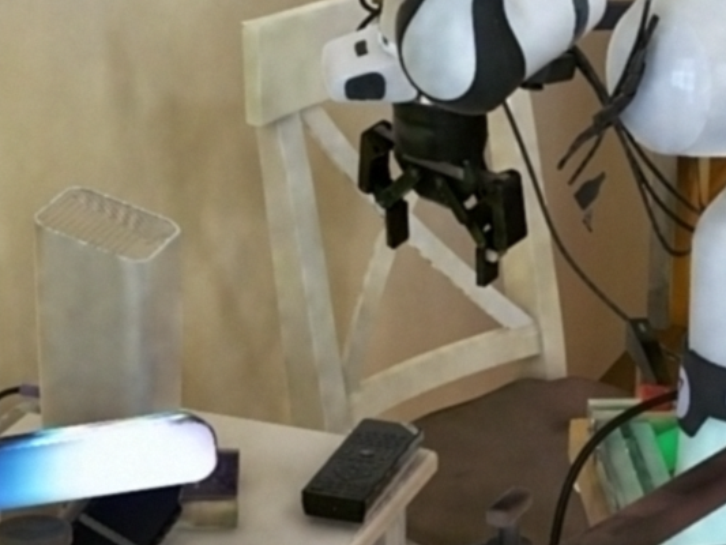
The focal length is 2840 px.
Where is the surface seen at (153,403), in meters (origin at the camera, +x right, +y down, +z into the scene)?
(-0.175, 0.110, 2.363)

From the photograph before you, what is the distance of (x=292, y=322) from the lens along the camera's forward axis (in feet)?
8.840

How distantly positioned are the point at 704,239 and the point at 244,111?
3.905 ft

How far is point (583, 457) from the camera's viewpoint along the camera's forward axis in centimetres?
202.4

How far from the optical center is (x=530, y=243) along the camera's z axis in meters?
2.907

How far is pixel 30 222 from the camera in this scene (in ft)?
8.254

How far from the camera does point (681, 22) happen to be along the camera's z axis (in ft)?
5.466

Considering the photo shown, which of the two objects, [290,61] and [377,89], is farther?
[290,61]

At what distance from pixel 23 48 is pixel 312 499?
0.490 m

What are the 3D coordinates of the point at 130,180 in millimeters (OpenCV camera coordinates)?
(-221, -87, 2690)

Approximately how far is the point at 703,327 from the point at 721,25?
21.9cm

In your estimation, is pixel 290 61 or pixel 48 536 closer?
pixel 48 536

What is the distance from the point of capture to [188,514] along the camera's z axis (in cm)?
226.3

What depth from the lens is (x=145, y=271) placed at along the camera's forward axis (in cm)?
231.4

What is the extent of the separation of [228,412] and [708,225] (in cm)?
126.2

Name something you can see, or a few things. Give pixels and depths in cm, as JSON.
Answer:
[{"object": "black remote control", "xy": [373, 444], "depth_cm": 236.4}, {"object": "white rounded box", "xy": [132, 288], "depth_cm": 231.4}]

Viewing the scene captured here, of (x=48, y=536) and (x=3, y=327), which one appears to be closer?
(x=48, y=536)

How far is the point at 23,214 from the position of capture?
2.502m
